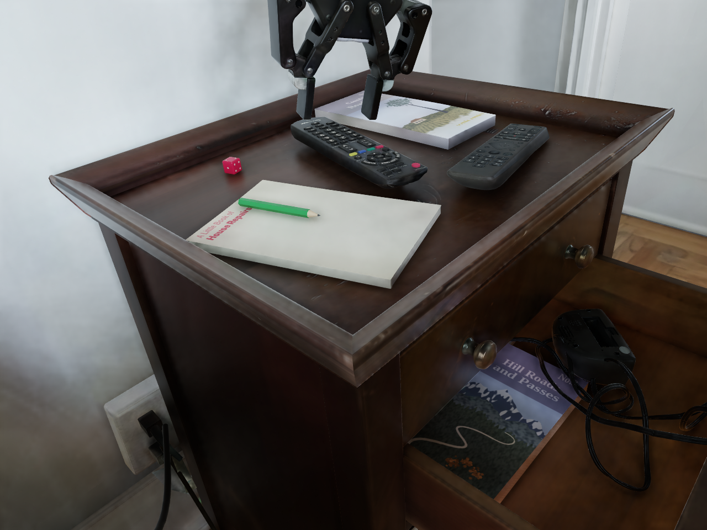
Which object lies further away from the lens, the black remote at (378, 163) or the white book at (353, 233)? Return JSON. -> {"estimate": "black remote"}
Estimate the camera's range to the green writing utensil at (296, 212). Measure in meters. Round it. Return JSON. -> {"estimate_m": 0.48}
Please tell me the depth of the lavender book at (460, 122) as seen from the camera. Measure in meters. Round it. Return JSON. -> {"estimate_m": 0.64}
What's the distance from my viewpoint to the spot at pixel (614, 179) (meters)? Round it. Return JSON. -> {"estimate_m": 0.60}
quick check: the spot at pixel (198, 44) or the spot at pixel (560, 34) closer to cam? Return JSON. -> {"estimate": "spot at pixel (198, 44)"}
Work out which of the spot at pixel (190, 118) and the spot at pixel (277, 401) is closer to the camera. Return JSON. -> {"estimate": "spot at pixel (277, 401)"}
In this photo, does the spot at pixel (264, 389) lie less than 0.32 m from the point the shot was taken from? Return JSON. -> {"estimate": false}
